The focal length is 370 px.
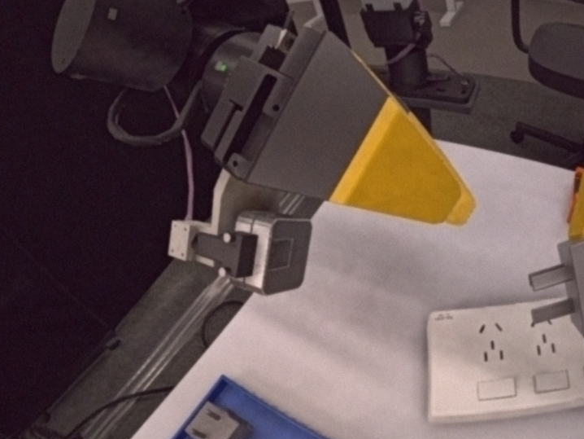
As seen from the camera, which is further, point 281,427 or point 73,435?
point 73,435

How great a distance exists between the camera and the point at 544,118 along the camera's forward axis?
131.3cm

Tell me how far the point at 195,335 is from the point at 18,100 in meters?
0.874

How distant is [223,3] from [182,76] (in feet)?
0.181

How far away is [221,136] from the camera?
0.148m

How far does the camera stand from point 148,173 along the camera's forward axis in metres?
1.185

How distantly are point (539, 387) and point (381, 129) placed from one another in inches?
9.09

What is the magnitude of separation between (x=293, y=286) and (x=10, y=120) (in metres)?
0.968

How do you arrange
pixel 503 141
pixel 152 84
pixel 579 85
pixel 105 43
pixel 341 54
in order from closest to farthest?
pixel 341 54 < pixel 105 43 < pixel 152 84 < pixel 579 85 < pixel 503 141

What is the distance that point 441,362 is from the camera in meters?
0.245

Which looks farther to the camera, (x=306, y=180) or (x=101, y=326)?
(x=101, y=326)

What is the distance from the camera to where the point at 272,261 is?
206 millimetres

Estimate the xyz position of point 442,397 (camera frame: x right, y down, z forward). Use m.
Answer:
(0.109, 0.124, 0.227)

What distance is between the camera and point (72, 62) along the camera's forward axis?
0.455 ft

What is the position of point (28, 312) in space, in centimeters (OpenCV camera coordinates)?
(-74.8, 27.0, 84.5)

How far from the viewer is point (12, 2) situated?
651mm

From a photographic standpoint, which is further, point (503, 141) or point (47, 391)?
point (503, 141)

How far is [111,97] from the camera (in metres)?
0.992

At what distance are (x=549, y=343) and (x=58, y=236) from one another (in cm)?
115.5

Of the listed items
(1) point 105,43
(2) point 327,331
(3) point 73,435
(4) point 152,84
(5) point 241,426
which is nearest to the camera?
(1) point 105,43

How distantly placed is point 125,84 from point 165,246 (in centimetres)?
120.4

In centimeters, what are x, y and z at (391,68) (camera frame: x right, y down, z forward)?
(15.1, -22.2, 50.4)

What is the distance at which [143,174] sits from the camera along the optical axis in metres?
1.174
